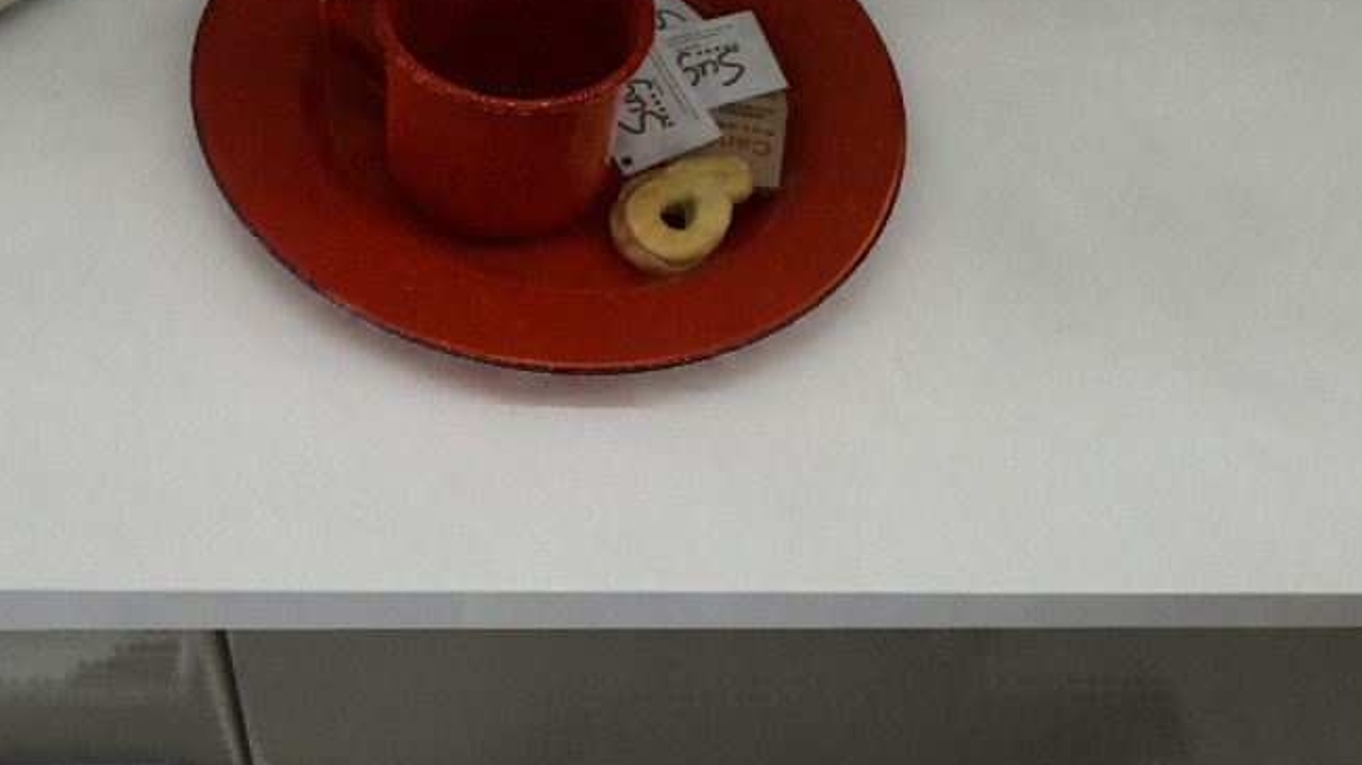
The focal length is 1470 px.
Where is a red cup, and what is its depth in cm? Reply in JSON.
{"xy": [482, 135], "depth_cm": 46.0}
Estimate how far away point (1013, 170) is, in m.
0.579
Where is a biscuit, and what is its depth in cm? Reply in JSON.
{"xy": [696, 187], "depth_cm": 51.9}
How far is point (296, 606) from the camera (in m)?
0.433
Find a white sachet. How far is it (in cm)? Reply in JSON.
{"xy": [709, 55], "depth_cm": 57.3}
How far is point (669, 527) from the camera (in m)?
0.458
